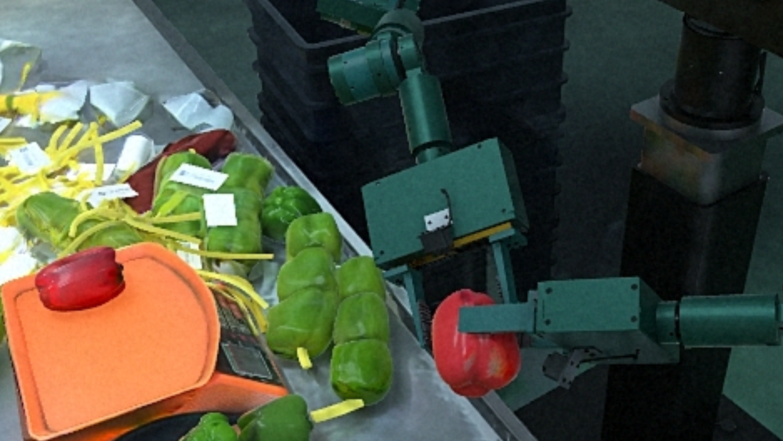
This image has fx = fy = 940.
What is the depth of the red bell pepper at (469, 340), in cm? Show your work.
Actual span ≈ 9.5 cm
Endpoints: (448, 297), (494, 389)
Span in pixels = √((494 - 448)² + (389 - 297)²) = 103 px
Distance from the camera = focal length · actual span / span in pixels = 940 · 9.5 / 103 = 86.7 cm
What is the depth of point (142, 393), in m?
1.04
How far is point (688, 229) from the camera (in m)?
1.24
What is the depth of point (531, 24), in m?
1.94
